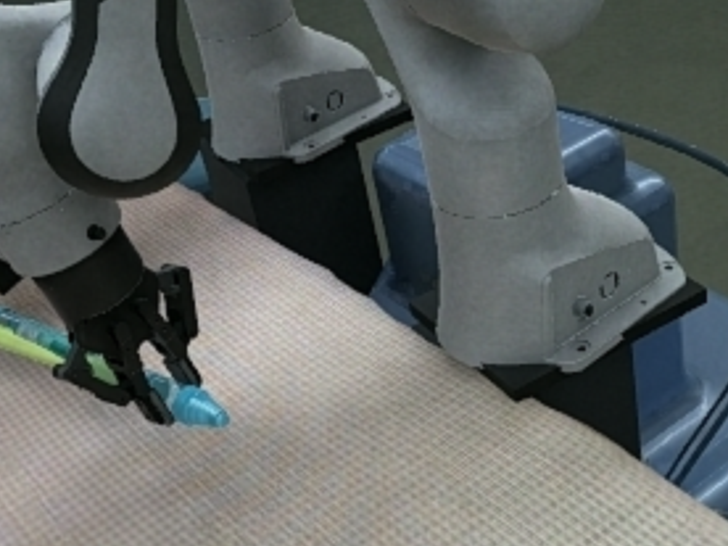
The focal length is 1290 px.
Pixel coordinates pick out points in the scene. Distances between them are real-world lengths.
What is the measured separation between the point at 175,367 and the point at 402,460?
0.196 meters

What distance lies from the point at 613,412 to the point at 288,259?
363mm

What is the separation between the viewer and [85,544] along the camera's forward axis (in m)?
1.002

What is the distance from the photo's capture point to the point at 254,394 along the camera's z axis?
1119mm

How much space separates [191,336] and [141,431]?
122mm

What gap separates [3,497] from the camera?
3.505ft

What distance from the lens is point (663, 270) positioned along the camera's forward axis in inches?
44.46

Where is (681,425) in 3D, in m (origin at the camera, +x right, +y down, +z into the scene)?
(0.374, 0.180, 1.494)

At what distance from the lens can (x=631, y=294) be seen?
43.31 inches

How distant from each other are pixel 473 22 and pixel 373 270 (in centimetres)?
72.7

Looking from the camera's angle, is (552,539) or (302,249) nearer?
(552,539)

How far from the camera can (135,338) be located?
3.279ft

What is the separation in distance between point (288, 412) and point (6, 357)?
0.315 meters

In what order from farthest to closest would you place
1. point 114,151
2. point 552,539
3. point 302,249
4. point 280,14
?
point 302,249, point 280,14, point 552,539, point 114,151

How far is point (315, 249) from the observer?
152.3 cm

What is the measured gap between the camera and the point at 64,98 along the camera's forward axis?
2.602ft

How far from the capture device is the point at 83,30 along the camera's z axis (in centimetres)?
78.3

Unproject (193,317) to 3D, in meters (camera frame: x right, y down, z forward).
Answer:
(-0.135, 0.036, 1.035)

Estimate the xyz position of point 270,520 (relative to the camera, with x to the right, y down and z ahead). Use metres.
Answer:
(-0.071, 0.189, 0.983)

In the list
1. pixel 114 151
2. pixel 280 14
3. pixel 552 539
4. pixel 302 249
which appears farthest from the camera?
pixel 302 249

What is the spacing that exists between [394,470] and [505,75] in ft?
1.036

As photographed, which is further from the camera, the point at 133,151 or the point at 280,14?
the point at 280,14

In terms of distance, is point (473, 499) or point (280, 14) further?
point (280, 14)
